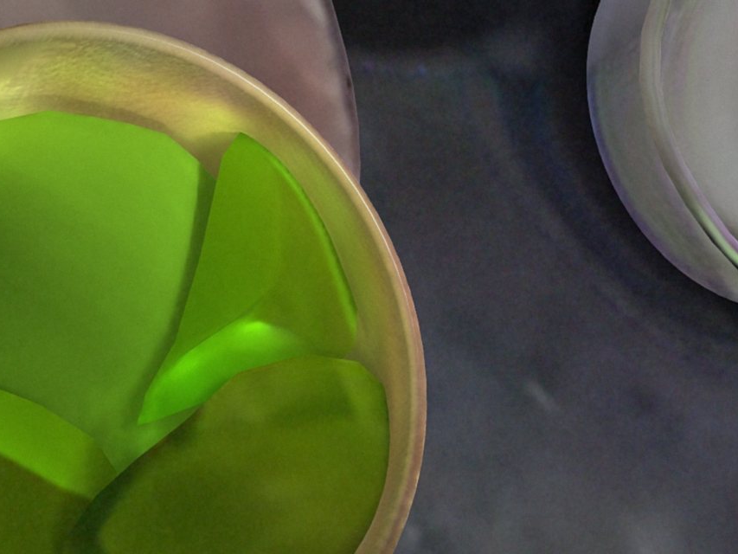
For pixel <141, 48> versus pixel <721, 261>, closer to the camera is pixel <141, 48>.
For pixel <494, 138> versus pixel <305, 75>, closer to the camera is pixel <305, 75>.
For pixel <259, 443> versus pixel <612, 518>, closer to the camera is pixel <259, 443>.
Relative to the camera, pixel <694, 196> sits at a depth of 66.9 cm.
